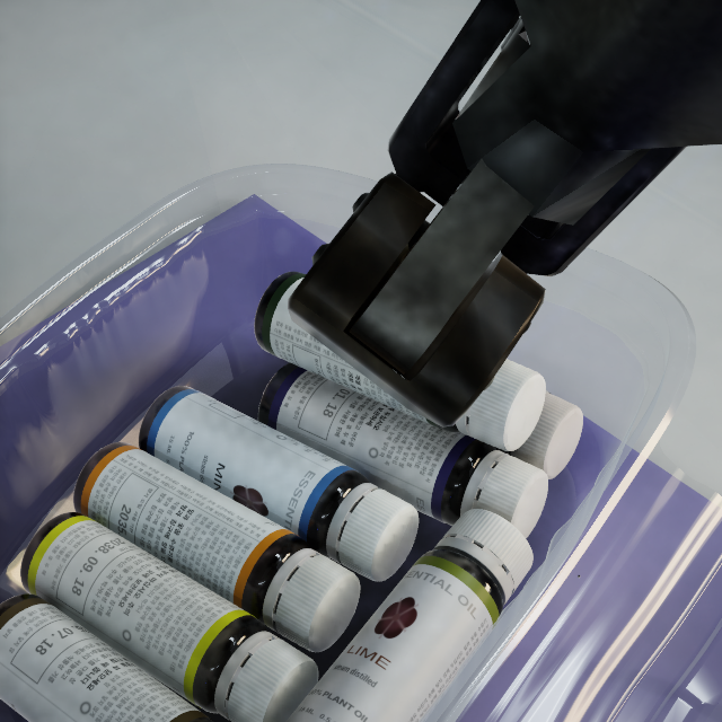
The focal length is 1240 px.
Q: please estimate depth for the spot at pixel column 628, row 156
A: 15.0 cm.
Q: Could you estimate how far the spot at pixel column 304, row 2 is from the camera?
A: 53.2 cm.
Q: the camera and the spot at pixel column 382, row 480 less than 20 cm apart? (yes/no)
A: No.
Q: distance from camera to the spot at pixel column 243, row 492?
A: 31.6 cm.
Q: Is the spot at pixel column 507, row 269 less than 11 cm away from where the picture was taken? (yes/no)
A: No.
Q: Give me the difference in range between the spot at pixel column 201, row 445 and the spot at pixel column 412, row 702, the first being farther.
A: 5.4 cm.
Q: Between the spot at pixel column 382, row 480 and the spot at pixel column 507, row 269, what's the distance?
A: 16.2 cm.
